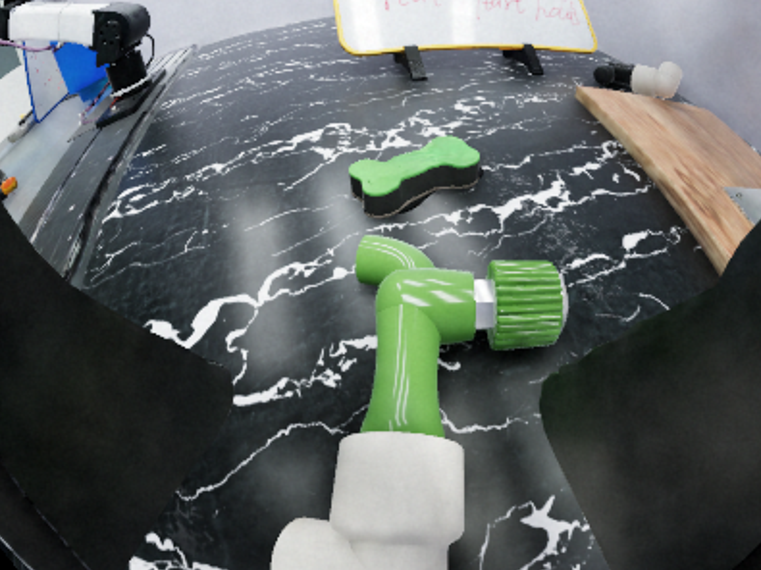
How far laterally do the gripper fingers have to travel to be aligned with pixel (x=99, y=156)? 13.2 inches left
What forward distance along the approach axis separates the fingertips from pixel (x=99, y=156)? About 8.1 inches
What is the two-direction offset between the gripper axis and pixel (x=515, y=436)? 1.8 inches right; 1.7 inches down
Are my finger tips less than 16 inches off from pixel (x=180, y=131)? Yep
